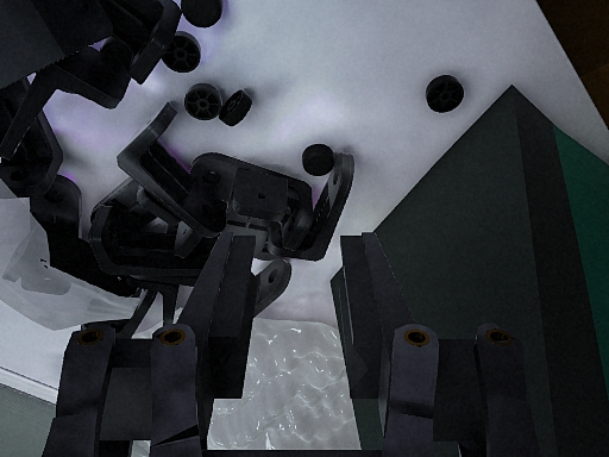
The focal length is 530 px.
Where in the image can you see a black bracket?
(88,81)

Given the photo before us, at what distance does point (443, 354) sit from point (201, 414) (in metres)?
0.060

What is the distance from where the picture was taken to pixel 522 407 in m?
0.104

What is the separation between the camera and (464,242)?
331 millimetres

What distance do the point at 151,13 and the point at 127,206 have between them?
0.497 ft

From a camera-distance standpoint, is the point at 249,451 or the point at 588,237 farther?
the point at 588,237

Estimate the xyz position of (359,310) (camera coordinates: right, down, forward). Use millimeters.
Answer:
(15, 22, 143)

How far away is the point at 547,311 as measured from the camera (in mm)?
272

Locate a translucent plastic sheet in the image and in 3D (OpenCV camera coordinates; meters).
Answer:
(30, 285), at (-0.201, 0.041, 0.384)

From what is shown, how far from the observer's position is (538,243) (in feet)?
0.945

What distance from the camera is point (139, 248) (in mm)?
391

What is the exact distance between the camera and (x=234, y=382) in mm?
140

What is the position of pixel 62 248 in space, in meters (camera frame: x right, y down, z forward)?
(-0.178, 0.014, 0.387)

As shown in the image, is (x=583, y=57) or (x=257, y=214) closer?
(x=257, y=214)

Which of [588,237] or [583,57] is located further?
[583,57]

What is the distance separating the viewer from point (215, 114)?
0.333m

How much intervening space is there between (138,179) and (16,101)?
0.090 metres

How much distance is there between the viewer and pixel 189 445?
96 millimetres

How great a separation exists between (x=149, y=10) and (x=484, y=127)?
0.217 metres
